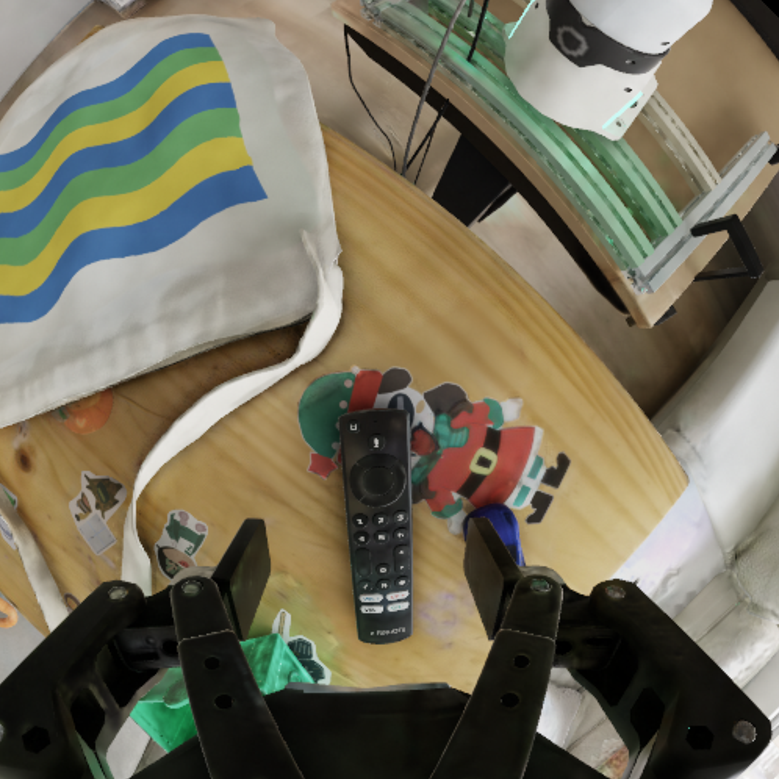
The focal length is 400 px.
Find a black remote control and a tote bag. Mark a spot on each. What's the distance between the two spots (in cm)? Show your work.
Black remote control: pixel (382, 609), depth ≈ 22.7 cm
Tote bag: pixel (166, 138), depth ≈ 17.6 cm
Offset in the image plane ≈ 31.3 cm
Depth offset = 22.7 - 17.6 = 5.1 cm
Straight-line distance = sqrt(offset in the image plane^2 + depth offset^2) = sqrt(31.3^2 + 5.1^2) = 31.7 cm
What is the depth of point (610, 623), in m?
0.070
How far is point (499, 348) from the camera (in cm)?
20.8
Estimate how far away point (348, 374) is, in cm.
21.3
